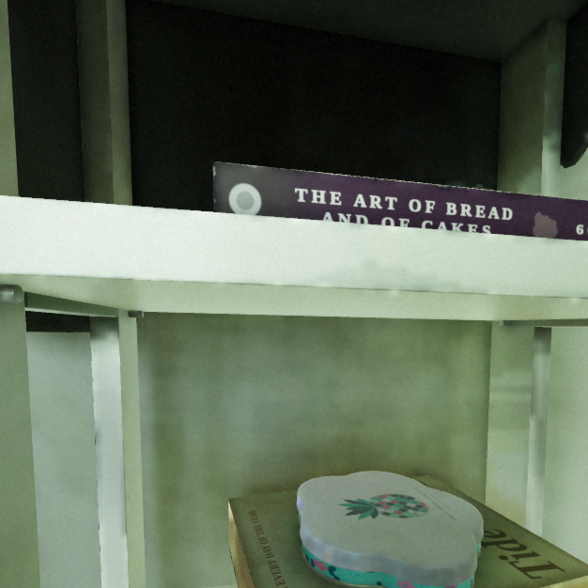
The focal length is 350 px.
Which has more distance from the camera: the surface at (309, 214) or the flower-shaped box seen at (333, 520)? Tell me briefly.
The flower-shaped box seen at (333, 520) is the more distant one.
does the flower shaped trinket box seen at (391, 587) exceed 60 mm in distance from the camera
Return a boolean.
true
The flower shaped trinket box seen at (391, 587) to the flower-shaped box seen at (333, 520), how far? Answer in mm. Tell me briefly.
Just about 43 mm.
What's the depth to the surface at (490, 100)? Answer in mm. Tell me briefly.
332 mm, roughly.
